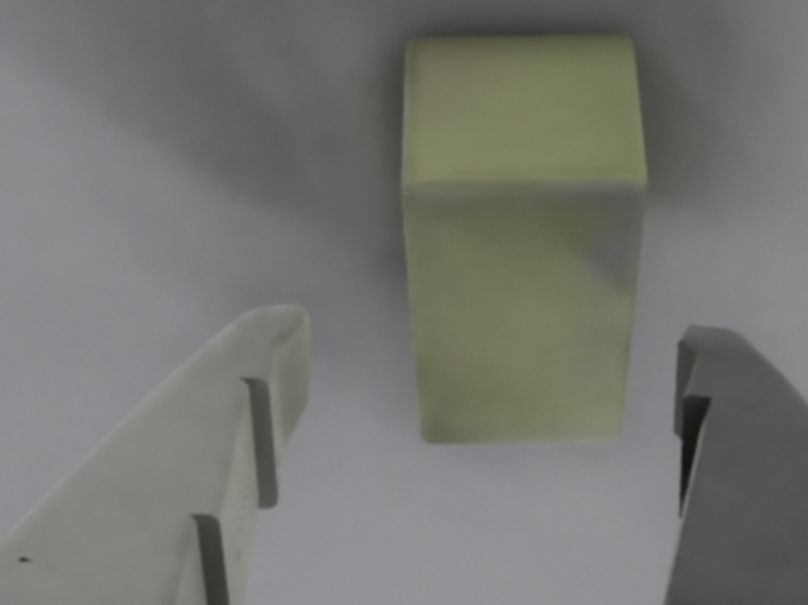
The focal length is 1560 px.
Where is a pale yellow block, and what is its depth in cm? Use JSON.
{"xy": [524, 286], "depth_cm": 14.2}
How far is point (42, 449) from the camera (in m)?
0.199
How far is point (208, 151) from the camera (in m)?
0.157
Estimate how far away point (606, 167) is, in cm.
13.3
